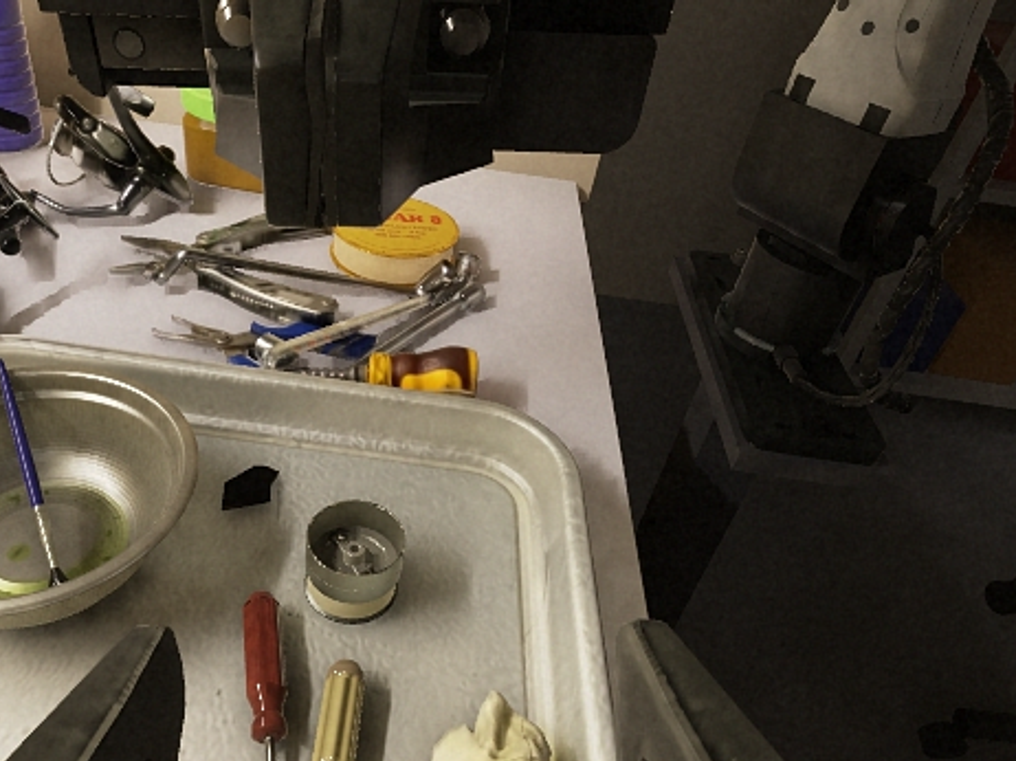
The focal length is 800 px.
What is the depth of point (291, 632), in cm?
31.9
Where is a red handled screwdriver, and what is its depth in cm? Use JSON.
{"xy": [269, 621], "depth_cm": 30.5}
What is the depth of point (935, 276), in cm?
37.5
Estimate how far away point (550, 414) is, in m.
0.447
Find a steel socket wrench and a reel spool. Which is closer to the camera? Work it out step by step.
Steel socket wrench: at (280, 355), depth ≈ 42.5 cm
Reel spool: at (357, 568), depth ≈ 32.3 cm
Compare the depths: 32.3 < 42.5
Closer: reel spool
